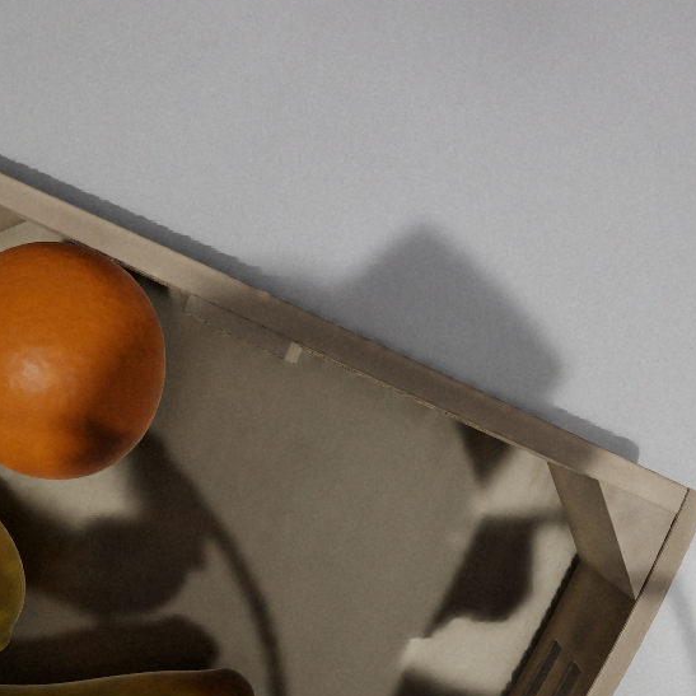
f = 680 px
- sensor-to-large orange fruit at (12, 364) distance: 15.6cm
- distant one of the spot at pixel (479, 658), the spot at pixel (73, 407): the spot at pixel (479, 658)
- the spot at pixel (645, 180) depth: 23.5cm
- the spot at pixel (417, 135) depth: 23.4cm
